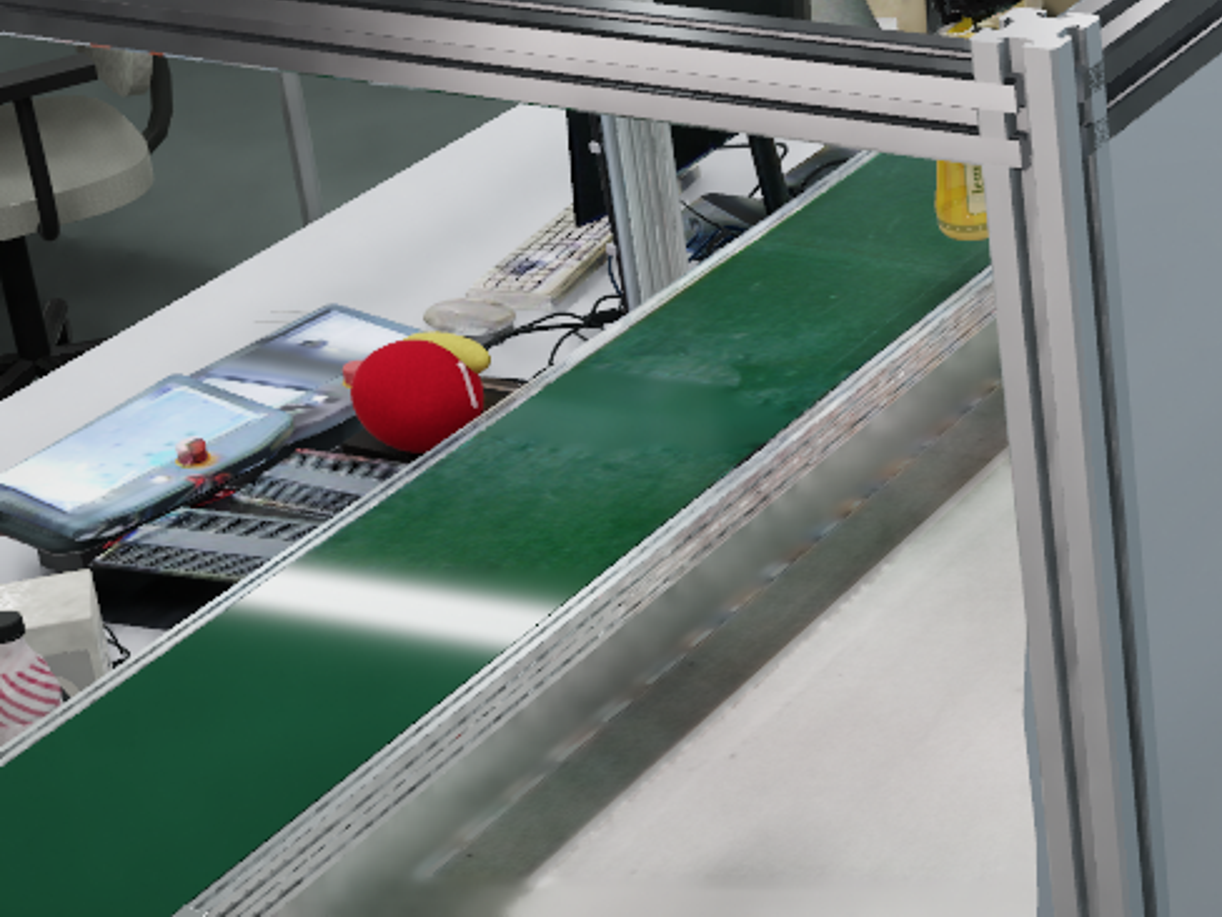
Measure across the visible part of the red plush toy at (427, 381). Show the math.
True size ≈ 14.3 cm
Edge pixels: (365, 425), (481, 345)
Apparent size = √((481 - 365)² + (425 - 345)²) = 141 px
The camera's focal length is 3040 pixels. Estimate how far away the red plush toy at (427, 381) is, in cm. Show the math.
Distance from the camera = focal length · true size / apparent size = 3040 · 14.3 / 141 = 308.3 cm
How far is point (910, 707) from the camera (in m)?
2.56
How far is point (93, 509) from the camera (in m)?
3.00
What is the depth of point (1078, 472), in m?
1.26
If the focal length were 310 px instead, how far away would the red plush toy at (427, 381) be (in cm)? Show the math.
Distance from the camera = focal length · true size / apparent size = 310 · 14.3 / 141 = 31.4 cm
